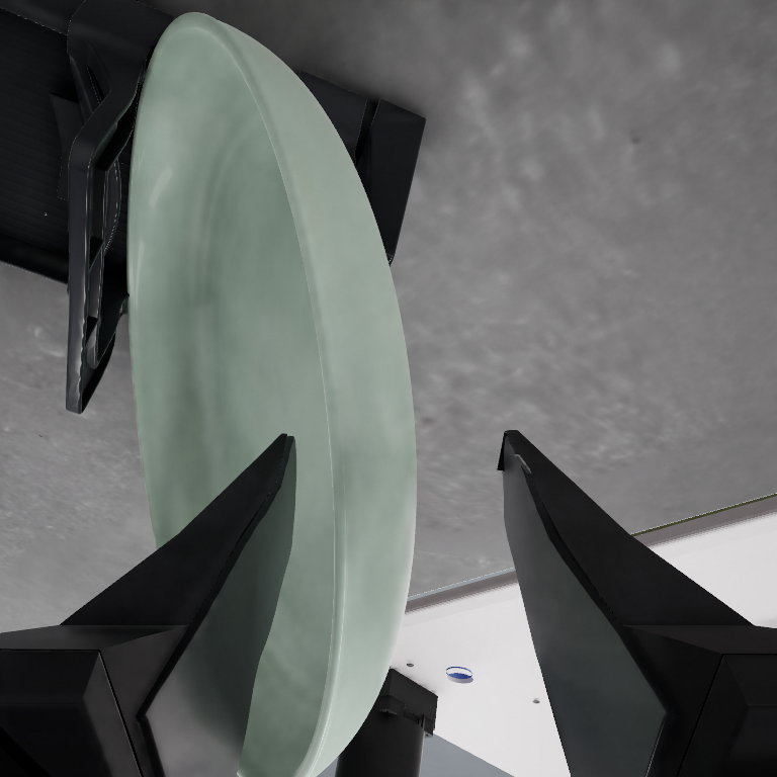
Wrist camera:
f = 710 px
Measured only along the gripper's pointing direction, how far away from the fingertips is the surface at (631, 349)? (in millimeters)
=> About 130 millimeters, forward only.
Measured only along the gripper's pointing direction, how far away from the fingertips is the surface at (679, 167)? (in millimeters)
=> About 112 millimeters, forward only.
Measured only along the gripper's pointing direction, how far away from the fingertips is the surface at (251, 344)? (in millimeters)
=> About 84 millimeters, forward only.
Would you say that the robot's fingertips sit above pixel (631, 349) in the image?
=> No.
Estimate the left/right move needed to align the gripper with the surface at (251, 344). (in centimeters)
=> 4.5 centimeters left, roughly.
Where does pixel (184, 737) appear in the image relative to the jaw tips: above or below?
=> In the image, pixel (184, 737) is below the jaw tips.
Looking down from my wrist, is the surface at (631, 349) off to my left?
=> no
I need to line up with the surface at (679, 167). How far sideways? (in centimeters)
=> 8.9 centimeters right, roughly.
